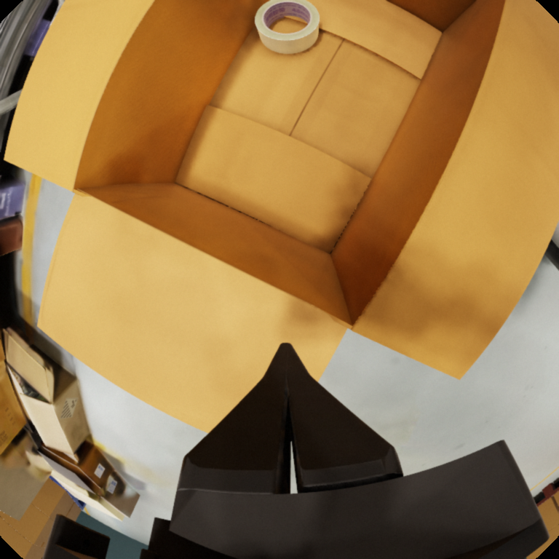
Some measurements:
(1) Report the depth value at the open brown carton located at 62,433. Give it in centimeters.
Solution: around 61.8 centimeters
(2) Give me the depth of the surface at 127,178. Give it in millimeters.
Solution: around 293 millimeters
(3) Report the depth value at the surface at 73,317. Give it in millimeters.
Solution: around 214 millimeters
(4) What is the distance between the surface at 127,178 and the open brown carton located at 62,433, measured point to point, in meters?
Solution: around 0.992 meters
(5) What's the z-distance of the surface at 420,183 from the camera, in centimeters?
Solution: around 21.0 centimeters
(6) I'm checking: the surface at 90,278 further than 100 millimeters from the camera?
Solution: yes
